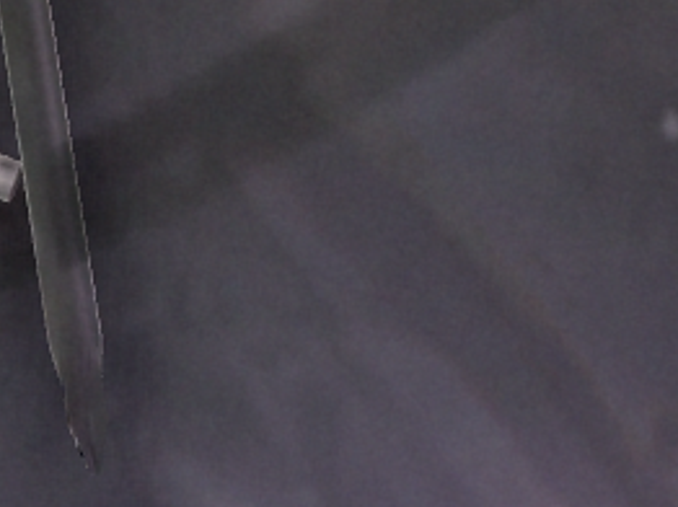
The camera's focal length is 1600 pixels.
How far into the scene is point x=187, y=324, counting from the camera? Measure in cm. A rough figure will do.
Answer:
13 centimetres
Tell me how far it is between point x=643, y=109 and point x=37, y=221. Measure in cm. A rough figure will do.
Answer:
5 centimetres
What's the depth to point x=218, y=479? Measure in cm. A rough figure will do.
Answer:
13 centimetres
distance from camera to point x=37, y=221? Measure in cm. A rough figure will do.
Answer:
12 centimetres
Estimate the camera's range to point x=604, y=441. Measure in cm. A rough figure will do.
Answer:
13 centimetres
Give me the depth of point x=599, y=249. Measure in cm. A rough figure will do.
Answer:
14 centimetres
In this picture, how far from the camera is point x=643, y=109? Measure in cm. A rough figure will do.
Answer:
14 centimetres
